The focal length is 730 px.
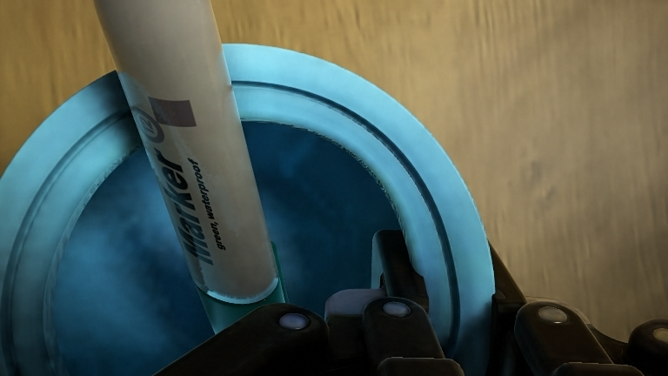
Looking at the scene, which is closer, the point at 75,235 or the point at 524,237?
the point at 75,235

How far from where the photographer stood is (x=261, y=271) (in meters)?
0.156

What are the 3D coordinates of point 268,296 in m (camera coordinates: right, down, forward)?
(-0.015, 0.024, 0.164)

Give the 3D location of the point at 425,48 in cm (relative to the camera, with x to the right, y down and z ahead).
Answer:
(3.2, -4.9, 25.3)

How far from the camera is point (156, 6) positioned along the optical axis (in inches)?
4.08

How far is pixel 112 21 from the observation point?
0.108m

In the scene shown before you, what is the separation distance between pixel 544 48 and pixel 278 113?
14.3 centimetres

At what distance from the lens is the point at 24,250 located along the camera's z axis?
0.140 meters

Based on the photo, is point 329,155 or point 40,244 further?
point 329,155

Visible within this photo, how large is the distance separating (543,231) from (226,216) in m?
0.147

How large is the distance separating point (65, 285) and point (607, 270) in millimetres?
177

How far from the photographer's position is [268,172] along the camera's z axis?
0.694 feet

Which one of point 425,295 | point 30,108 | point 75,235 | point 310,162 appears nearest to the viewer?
point 425,295

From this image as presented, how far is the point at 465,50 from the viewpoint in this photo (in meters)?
0.254

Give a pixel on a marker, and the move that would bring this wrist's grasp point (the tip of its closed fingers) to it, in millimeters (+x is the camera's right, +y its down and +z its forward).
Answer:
(173, 97), offset (-48, -35, -58)

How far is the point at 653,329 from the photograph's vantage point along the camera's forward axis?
126 millimetres

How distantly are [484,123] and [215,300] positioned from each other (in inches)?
5.06

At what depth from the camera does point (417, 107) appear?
0.253 meters
